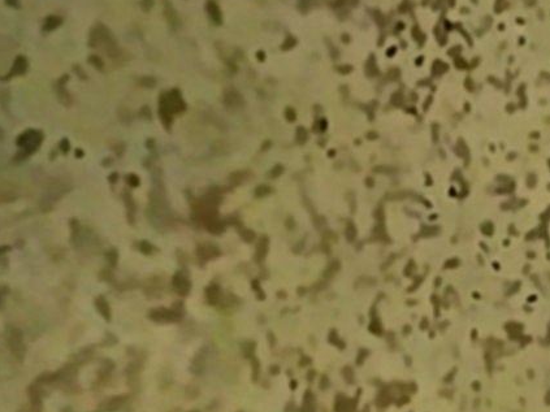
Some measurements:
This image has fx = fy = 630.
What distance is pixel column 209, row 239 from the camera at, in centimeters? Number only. 21.0
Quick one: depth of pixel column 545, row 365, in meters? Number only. 0.271
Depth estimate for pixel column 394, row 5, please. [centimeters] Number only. 23.2
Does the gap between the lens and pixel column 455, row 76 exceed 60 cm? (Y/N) N
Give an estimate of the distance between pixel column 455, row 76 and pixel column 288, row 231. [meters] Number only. 0.082
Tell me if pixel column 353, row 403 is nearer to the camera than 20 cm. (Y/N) N
